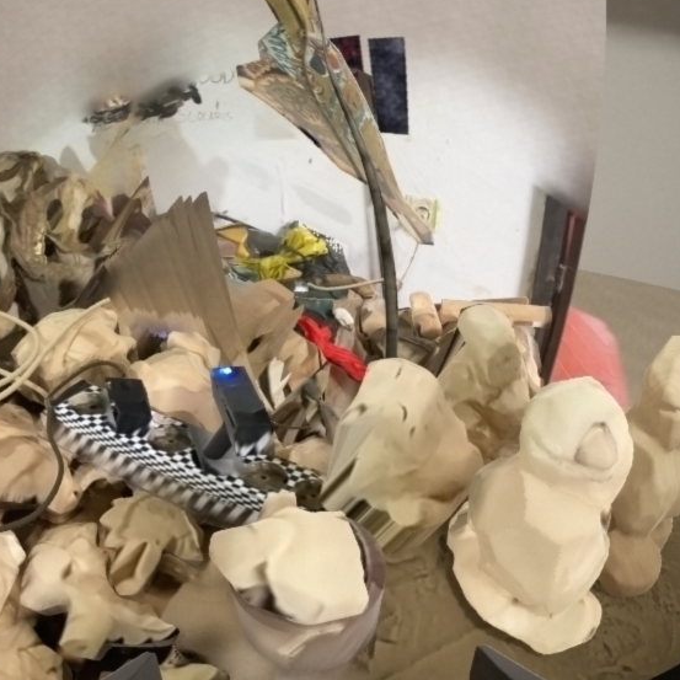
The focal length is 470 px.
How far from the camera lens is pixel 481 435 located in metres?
0.401

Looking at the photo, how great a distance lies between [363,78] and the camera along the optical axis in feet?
2.976

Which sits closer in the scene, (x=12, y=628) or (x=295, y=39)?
(x=12, y=628)

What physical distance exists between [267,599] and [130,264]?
1.711ft

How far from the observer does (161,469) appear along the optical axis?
0.355 m

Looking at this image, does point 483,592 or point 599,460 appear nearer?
point 599,460

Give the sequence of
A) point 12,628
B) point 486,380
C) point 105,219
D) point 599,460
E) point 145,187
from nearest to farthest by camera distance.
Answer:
point 599,460
point 12,628
point 486,380
point 145,187
point 105,219

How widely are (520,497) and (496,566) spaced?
52mm

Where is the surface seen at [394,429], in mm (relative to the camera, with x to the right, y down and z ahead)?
(38, 62, 320)

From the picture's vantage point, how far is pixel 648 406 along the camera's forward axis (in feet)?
0.851

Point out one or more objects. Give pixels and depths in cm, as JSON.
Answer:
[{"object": "pale figurine", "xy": [566, 456], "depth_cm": 20.3}, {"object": "rough carving", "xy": [127, 524], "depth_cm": 32.2}]

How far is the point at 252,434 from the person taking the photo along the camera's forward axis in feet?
1.070

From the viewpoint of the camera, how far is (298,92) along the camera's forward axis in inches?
12.03

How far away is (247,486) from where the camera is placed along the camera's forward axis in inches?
14.10

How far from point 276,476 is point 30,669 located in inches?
9.81

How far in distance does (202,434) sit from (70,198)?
61.7 cm

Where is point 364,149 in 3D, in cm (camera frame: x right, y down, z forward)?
(1.7, -12.9, 30.1)

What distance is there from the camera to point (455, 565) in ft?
0.948
